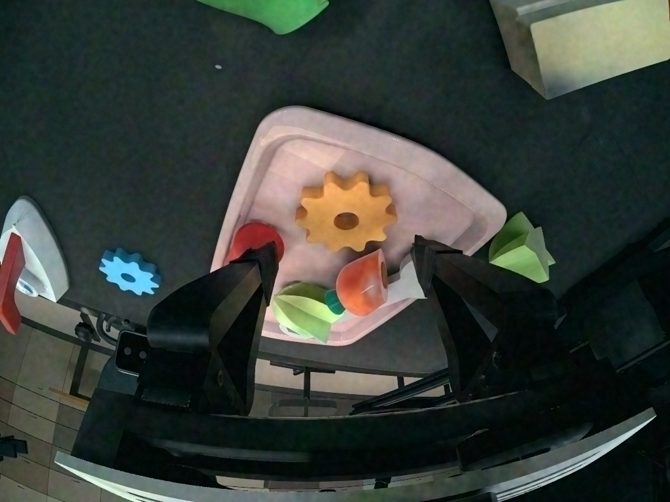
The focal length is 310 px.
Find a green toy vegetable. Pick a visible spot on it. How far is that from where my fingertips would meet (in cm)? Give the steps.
Where the fingertips would meet: at (344, 242), depth ≈ 15.0 cm
Green toy vegetable: at (306, 306), depth ≈ 21.2 cm
Ahead = object depth - fingertip depth = 21.2 - 15.0 = 6.2 cm
Right of the fingertips ≈ -2.4 cm
Down from the fingertips ≈ 4.2 cm
Distance = √(ahead² + right² + down²) = √(6.2² + (-2.4)² + 4.2²) = 7.9 cm
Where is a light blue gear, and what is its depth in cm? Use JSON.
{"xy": [122, 268], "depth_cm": 20.0}
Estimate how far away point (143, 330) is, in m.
0.308
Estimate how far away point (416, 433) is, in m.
0.058
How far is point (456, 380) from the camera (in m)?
0.106
